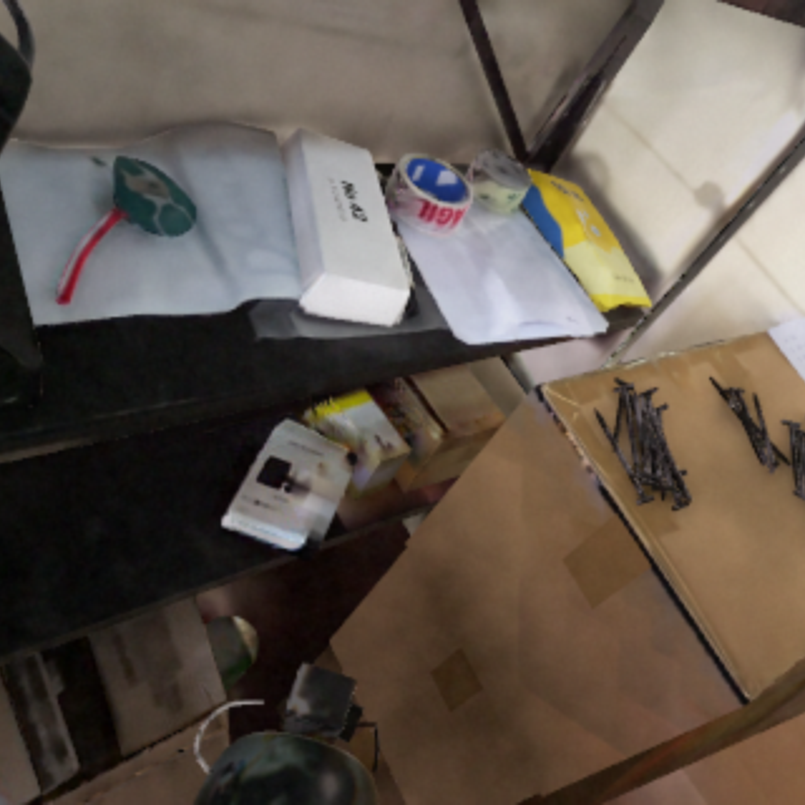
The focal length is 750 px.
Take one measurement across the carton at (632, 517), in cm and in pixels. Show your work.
Actual size ~ 28.8 cm
Edge pixels: (528, 393), (772, 683)
Size in pixels = sqrt((772 - 528)**2 + (683 - 393)**2) = 379 px
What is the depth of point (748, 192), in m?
0.92
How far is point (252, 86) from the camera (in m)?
0.77
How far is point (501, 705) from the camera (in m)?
0.75
